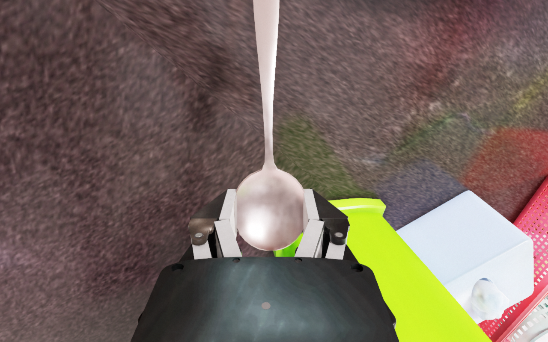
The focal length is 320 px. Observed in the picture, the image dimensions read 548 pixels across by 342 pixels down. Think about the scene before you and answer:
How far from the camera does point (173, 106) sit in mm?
261

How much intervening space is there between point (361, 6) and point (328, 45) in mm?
38

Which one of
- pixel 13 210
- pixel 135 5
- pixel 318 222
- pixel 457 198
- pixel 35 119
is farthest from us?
pixel 457 198

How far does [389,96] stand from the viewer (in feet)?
1.004

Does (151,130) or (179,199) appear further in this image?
(179,199)

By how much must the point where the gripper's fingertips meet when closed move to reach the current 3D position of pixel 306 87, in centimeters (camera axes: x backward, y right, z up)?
(-6.5, 3.1, 9.8)

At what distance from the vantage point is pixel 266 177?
0.208m

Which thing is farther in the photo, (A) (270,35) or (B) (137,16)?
(B) (137,16)

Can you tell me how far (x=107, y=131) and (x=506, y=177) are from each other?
0.469m

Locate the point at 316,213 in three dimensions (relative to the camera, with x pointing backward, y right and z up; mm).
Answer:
(-180, 24, -24)

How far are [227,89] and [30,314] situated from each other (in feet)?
1.068

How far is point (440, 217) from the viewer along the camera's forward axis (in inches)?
15.76

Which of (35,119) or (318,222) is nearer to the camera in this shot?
(318,222)

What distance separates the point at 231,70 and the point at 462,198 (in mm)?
332

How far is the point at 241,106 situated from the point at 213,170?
6.8cm

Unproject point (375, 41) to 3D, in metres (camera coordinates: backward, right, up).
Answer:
(-0.273, 0.088, 0.112)

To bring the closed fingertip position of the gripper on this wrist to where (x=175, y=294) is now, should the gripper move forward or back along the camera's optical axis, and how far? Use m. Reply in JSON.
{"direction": "back", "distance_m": 0.107}

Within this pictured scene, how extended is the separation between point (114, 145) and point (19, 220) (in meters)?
0.113

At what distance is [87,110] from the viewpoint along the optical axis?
0.808 ft

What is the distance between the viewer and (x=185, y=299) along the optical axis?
0.347 feet

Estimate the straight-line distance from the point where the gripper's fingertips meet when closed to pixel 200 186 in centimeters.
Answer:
11.6

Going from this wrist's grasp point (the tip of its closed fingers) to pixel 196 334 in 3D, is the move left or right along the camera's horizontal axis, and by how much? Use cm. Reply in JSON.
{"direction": "left", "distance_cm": 2.0}

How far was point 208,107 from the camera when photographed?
268 mm

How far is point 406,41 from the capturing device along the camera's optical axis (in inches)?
11.03

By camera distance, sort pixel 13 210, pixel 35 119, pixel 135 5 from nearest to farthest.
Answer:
pixel 135 5 → pixel 35 119 → pixel 13 210

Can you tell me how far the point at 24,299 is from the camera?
0.329 meters

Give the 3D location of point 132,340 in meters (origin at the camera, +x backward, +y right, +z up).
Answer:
(-0.092, -0.041, -0.049)
